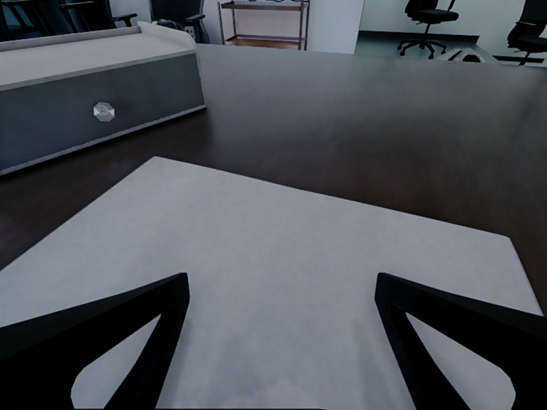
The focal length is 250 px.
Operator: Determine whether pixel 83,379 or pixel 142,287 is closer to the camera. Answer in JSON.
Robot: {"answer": "pixel 142,287"}
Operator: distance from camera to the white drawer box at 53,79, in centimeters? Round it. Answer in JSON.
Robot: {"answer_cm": 21}
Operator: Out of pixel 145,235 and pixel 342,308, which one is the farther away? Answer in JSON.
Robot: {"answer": "pixel 145,235"}
